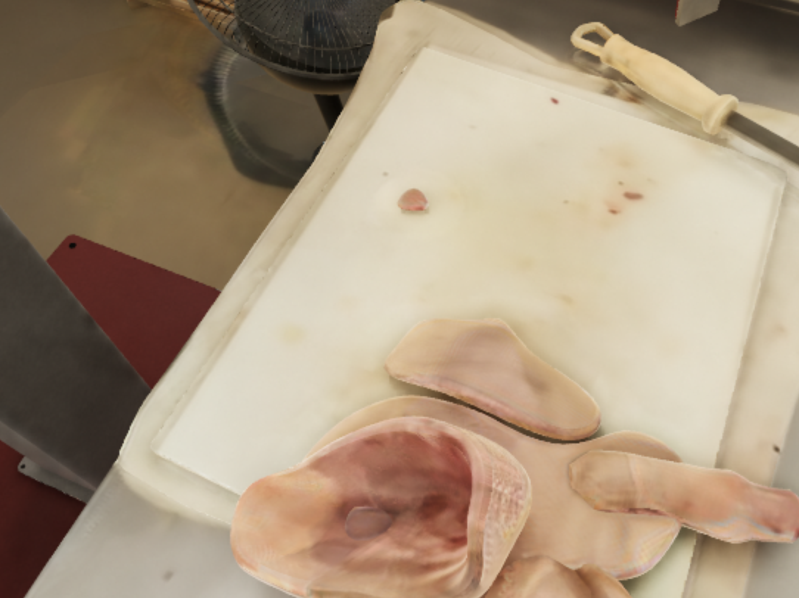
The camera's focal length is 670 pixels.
I'm wondering whether the raw chicken seen at (429, 354) is less wide than 10 cm. Answer in JSON.
=> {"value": true}
length the raw chicken seen at (429, 354) please
[centimetres] Answer in JSON.
=> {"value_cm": 11.3}
How far off is the sharpening steel from whoever took this picture? [centimetres] Answer in JSON.
=> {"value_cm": 46.3}
How far from the camera would you say the black round fan is? [centimetres] Answer in JSON.
=> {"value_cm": 115.1}
